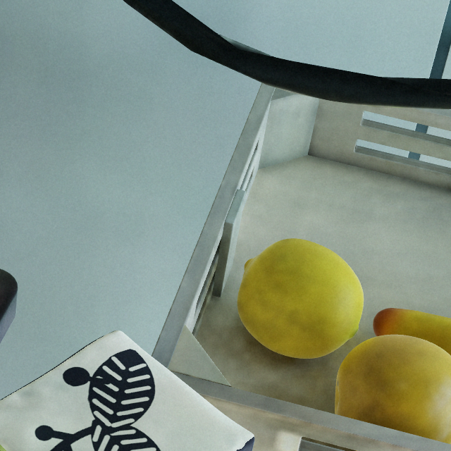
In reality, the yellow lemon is 61 millimetres wide.
